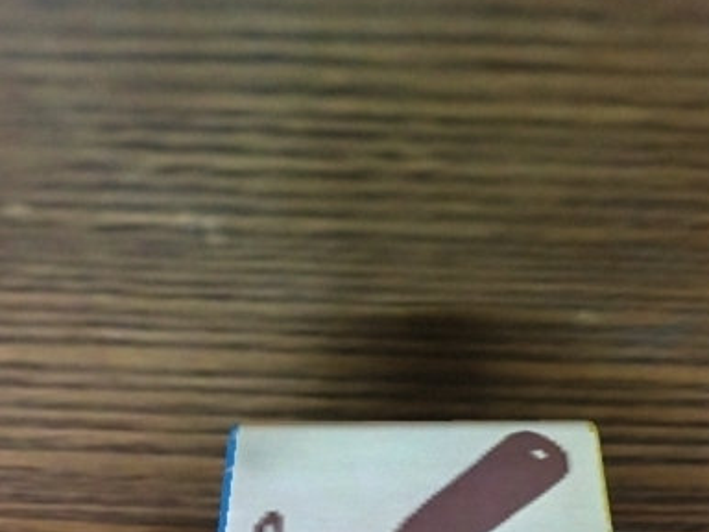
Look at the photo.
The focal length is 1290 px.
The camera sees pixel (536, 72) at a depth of 12 cm.
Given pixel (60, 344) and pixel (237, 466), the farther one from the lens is pixel (60, 344).
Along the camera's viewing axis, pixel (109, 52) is 12 cm out.
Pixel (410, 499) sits 10 cm from the camera.
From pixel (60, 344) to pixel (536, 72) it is 7 cm.
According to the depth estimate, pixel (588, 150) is 13 cm from the camera.
